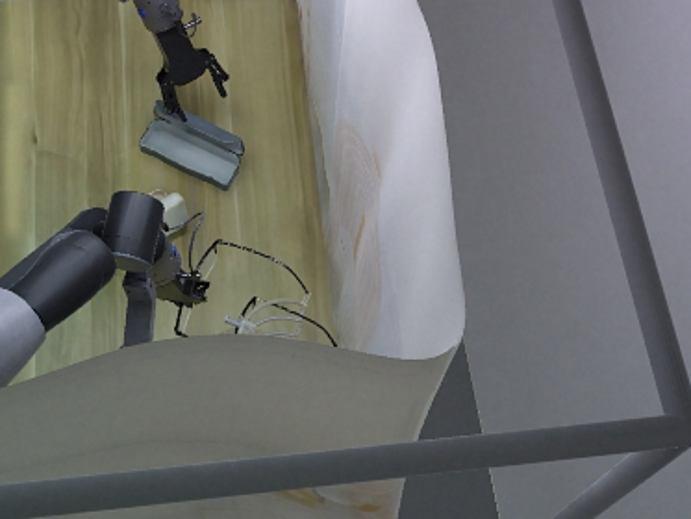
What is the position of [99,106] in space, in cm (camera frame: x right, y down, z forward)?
(-40.6, -25.2, 184.9)

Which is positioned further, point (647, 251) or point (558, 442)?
point (647, 251)

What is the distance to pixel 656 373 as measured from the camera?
758 mm

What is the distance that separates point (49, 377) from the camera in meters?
0.85

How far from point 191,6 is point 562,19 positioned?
1194mm

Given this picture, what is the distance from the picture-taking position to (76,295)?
3.687 ft

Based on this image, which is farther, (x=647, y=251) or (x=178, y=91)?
(x=178, y=91)

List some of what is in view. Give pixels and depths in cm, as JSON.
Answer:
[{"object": "clear display rack", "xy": [245, 327], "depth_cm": 152.2}, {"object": "grey glasses case", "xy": [210, 154], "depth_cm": 183.1}]

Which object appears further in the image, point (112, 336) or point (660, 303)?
point (112, 336)

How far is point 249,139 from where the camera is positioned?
1.86 m

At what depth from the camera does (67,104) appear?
6.050ft

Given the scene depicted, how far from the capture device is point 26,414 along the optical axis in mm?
898

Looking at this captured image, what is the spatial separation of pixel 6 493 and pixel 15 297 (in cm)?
44.6

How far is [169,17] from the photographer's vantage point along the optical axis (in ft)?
5.17

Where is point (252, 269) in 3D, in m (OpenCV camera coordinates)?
(-0.145, 0.016, 1.753)

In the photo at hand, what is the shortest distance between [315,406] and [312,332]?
71.0cm

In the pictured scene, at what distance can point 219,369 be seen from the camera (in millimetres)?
942

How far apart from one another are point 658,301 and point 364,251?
651 mm
